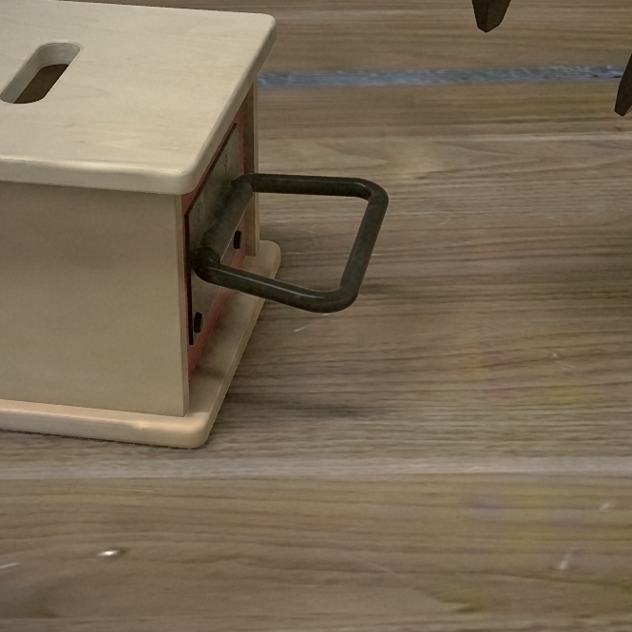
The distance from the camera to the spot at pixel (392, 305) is seventy-eight centimetres.
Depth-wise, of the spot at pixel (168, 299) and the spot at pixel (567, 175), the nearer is the spot at pixel (168, 299).
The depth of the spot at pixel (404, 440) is sixty-nine centimetres.
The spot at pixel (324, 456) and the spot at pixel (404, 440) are three centimetres apart.
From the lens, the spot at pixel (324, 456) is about sixty-eight centimetres away.
